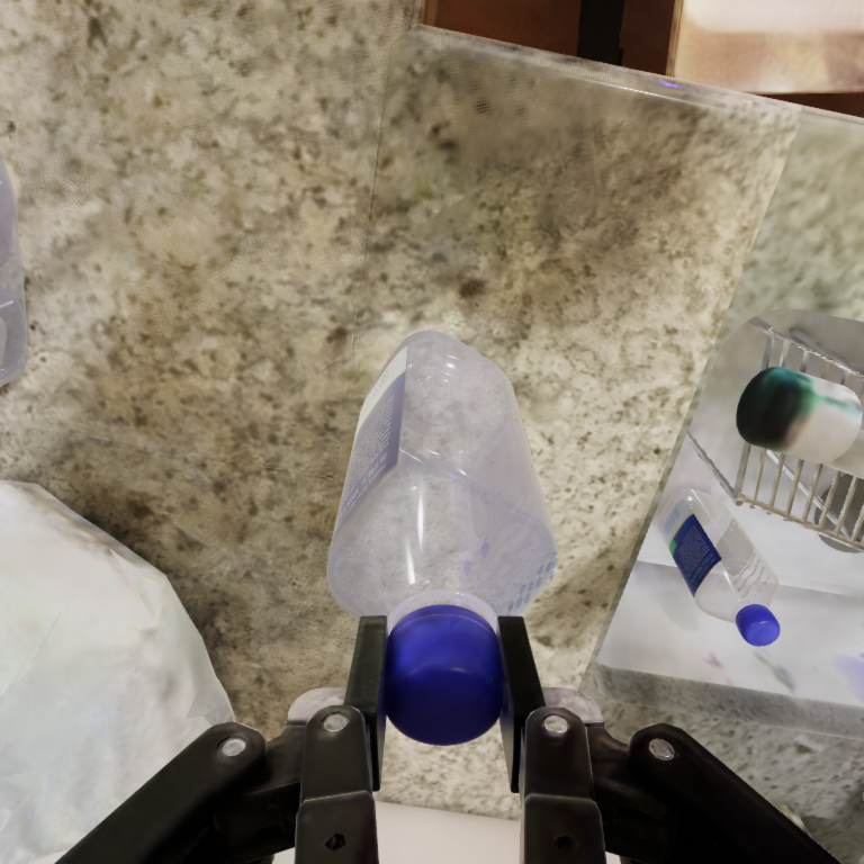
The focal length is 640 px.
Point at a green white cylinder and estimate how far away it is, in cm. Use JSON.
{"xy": [779, 402], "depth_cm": 38.2}
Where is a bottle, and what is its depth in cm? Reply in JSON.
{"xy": [413, 461], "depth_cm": 18.4}
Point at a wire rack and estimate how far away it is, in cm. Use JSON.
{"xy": [729, 491], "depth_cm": 48.0}
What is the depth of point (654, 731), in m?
0.121
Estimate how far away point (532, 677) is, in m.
0.142
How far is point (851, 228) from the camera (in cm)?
34.9
